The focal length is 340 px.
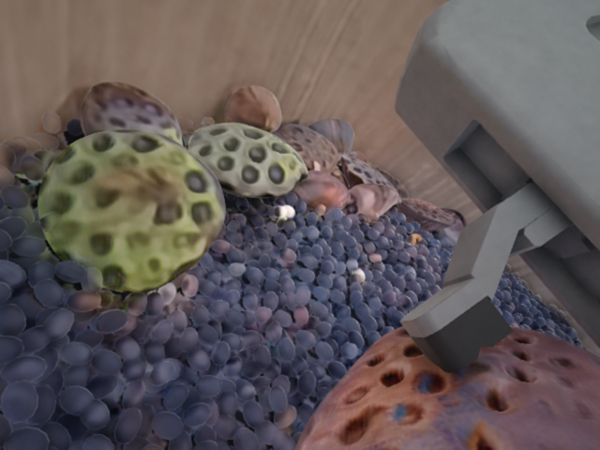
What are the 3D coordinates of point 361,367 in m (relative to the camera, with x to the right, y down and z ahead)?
(0.019, 0.044, 0.105)

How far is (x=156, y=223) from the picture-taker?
0.618 ft

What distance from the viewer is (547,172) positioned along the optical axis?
83 mm

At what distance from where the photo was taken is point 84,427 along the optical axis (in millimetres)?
153

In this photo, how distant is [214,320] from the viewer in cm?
22.2

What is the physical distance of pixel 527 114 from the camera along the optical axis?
0.09 m

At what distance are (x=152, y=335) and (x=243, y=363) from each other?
64 mm

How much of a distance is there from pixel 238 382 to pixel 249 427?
25mm

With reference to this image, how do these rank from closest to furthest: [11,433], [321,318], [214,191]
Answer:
[11,433]
[214,191]
[321,318]

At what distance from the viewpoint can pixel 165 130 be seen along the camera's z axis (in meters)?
0.25

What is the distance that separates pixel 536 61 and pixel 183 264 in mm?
181

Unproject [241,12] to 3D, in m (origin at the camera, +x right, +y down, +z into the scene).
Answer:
(-0.052, -0.187, 0.299)

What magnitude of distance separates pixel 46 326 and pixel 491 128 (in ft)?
0.62

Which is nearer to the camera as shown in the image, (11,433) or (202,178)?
(11,433)

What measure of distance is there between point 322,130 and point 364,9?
0.14m

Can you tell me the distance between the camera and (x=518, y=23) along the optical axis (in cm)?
9.5

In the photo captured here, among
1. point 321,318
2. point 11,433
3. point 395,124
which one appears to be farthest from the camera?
point 395,124

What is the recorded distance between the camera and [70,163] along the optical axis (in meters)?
0.19

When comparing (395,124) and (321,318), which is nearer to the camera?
(321,318)

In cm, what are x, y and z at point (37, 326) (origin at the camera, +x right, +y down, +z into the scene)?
(-11.7, 4.6, 15.2)

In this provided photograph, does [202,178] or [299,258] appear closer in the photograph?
[202,178]

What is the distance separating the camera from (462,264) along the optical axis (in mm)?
91

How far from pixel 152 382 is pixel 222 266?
0.10 metres
